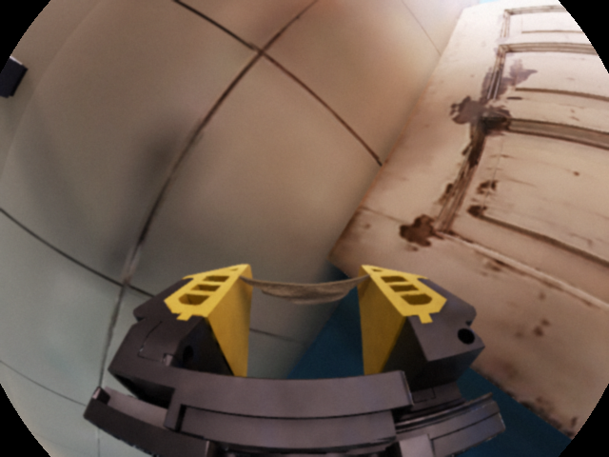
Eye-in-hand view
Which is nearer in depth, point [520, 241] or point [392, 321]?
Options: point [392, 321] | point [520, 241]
point [392, 321]
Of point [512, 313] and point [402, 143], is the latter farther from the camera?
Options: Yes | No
Yes
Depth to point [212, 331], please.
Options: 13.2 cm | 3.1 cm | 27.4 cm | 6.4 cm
6.4 cm
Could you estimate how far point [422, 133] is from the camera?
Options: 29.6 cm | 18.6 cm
29.6 cm
